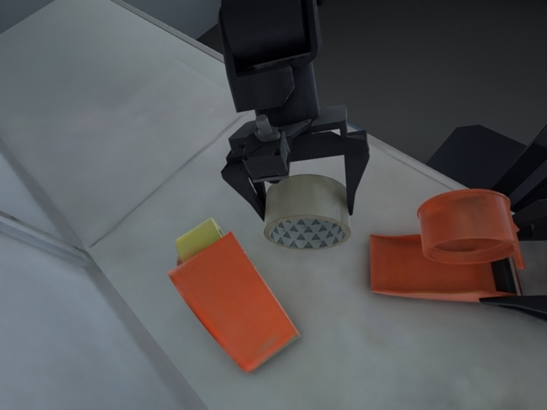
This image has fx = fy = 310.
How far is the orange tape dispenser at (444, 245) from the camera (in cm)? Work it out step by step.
True size ≈ 15.0 cm
Endpoints: (369, 248), (519, 244)
Size in pixels = √((519 − 369)² + (248 − 244)²) = 150 px
Distance = focal length × true size ÷ size in pixels = 310 × 15.0 ÷ 150 = 31.0 cm
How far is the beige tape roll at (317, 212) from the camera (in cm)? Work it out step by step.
True size ≈ 8.0 cm
Endpoints: (265, 212), (348, 212)
Size in pixels = 348 − 265 = 83 px
Distance = focal length × true size ÷ size in pixels = 310 × 8.0 ÷ 83 = 29.9 cm
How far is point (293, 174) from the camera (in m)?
0.463
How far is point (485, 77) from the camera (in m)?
1.693
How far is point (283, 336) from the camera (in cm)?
32.6
